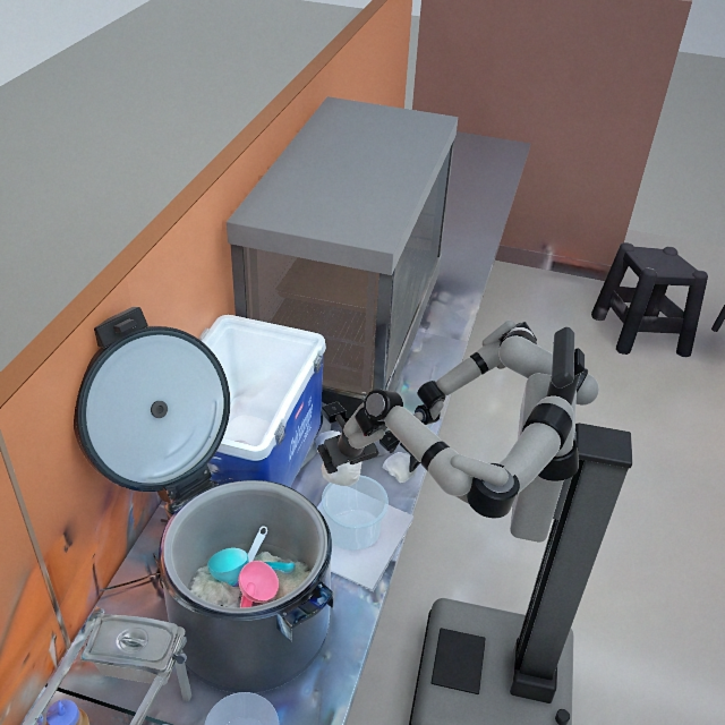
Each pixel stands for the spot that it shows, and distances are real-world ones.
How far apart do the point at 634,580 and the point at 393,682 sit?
3.334 feet

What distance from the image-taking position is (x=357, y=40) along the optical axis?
321.0 cm

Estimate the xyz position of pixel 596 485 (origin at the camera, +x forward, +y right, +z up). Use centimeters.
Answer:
(193.6, 55.0, -28.9)

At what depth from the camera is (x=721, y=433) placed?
3.736 m

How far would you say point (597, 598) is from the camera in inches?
119.08

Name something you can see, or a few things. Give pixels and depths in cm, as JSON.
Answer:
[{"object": "white sheet", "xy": [364, 561], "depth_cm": 217.5}, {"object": "rice cooker inner pot", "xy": [235, 525], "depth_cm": 201.2}, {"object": "pink scoop", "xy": [257, 573], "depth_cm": 195.8}, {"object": "black rice cooker", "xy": [177, 425], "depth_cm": 189.3}]

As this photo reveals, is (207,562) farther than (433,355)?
No

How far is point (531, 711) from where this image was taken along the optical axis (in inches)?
97.68

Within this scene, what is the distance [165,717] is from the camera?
6.021ft

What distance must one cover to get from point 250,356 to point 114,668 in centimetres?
99.6

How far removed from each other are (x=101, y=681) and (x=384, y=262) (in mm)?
1227

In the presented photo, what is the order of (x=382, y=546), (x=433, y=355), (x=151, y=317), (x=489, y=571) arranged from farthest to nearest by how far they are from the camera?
(x=489, y=571) → (x=433, y=355) → (x=382, y=546) → (x=151, y=317)

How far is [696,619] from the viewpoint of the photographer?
2976mm

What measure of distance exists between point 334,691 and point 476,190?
2.538 metres

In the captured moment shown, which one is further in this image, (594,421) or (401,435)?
(594,421)

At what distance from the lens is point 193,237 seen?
2139 millimetres

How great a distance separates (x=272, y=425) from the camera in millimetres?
2065

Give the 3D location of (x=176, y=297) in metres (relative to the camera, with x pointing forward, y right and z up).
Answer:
(2.117, -0.479, 0.167)
